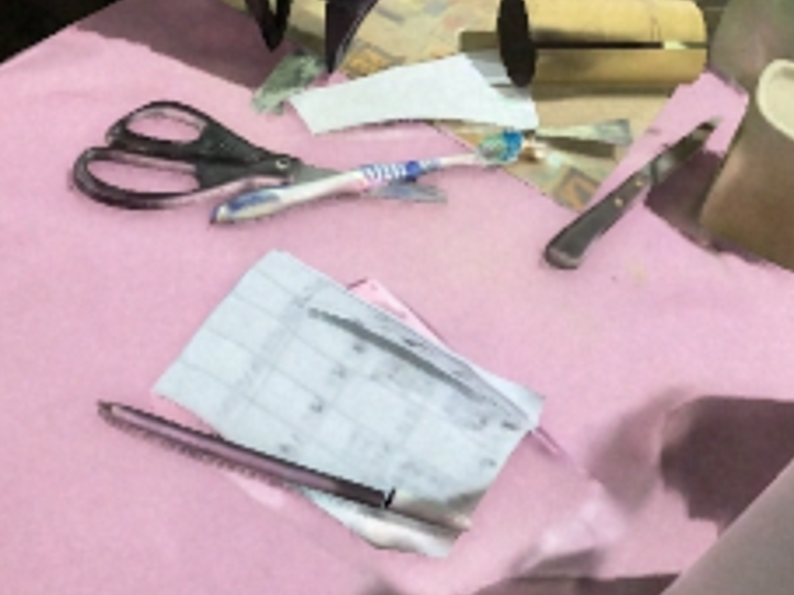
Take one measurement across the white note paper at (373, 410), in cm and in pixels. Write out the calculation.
True size: about 16.0 cm
Opposite edges: (207, 318), (495, 479)
Apparent size = sqrt((495 - 207)^2 + (479 - 318)^2) = 330 px
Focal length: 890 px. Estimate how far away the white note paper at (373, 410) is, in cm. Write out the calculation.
Distance = focal length * true size / apparent size = 890 * 16.0 / 330 = 43.2 cm
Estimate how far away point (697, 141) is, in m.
0.599
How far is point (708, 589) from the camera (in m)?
0.290
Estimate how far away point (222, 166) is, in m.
0.491
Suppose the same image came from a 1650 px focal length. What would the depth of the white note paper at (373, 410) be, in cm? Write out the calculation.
Distance = focal length * true size / apparent size = 1650 * 16.0 / 330 = 80.0 cm
